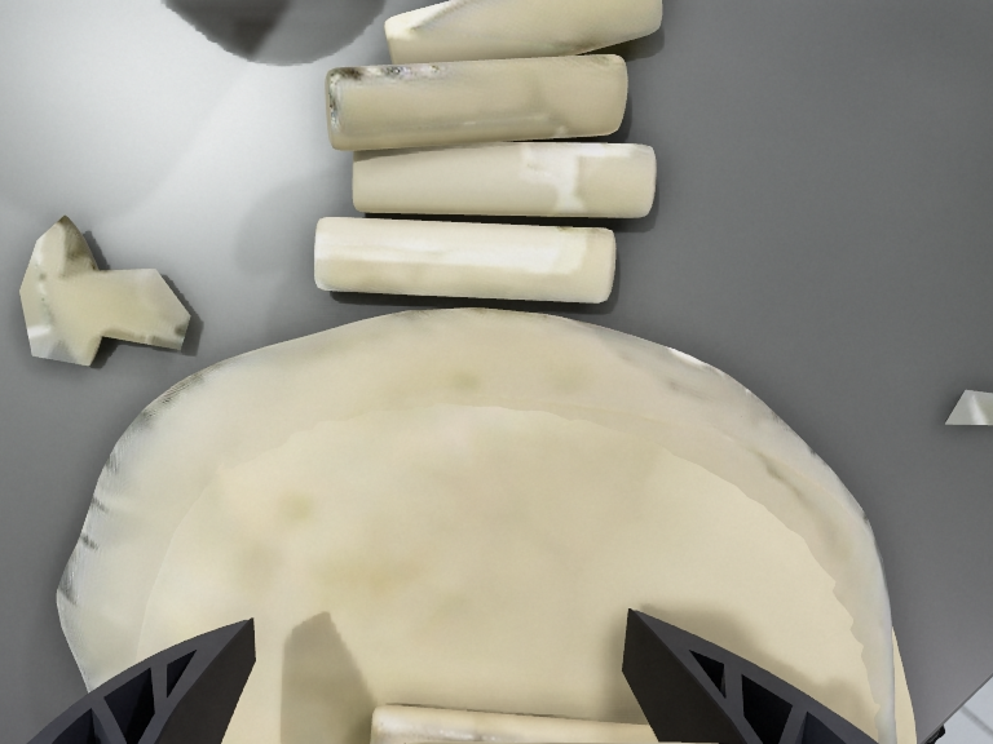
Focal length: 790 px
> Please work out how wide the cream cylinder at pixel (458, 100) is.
approximately 2.0 cm
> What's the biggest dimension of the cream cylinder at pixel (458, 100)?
approximately 7.9 cm
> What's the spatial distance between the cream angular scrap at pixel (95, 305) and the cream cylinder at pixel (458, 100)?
approximately 11.5 cm
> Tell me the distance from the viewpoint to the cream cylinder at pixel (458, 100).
approximately 19.9 cm
